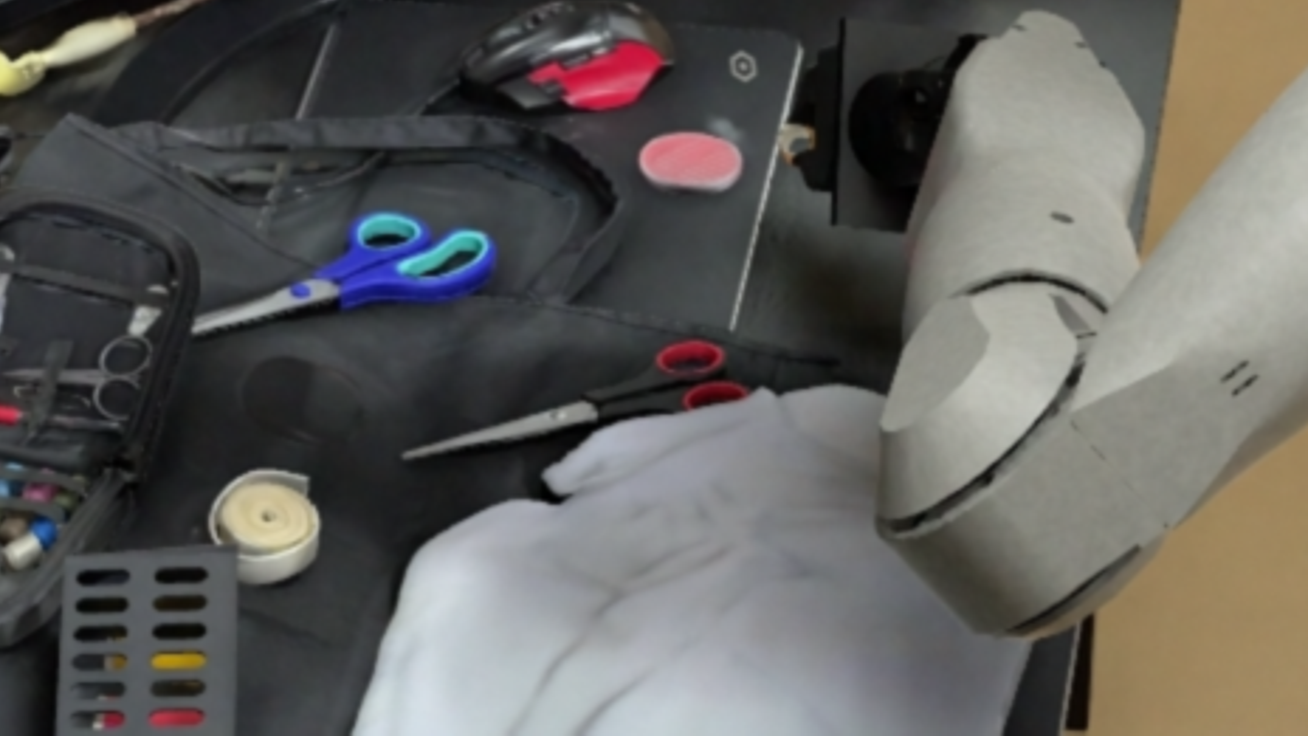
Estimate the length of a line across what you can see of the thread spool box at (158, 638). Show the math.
True size ≈ 7.9 cm
Opposite edges: (59, 638), (236, 638)
Apparent size = 236 - 59 = 177 px
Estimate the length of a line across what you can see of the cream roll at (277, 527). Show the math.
True size ≈ 5.5 cm
Opposite edges: (208, 527), (318, 527)
Apparent size = 318 - 208 = 110 px
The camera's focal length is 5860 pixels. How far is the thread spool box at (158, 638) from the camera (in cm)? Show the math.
Distance = focal length * true size / apparent size = 5860 * 7.9 / 177 = 261.5 cm
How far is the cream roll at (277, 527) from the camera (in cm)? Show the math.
Distance = focal length * true size / apparent size = 5860 * 5.5 / 110 = 293.0 cm
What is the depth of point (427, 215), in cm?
307.3
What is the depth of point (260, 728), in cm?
270.7
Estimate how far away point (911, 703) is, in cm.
270.6
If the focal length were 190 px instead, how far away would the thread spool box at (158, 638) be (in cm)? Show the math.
Distance = focal length * true size / apparent size = 190 * 7.9 / 177 = 8.5 cm
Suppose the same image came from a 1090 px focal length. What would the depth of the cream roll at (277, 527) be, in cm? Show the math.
Distance = focal length * true size / apparent size = 1090 * 5.5 / 110 = 54.5 cm
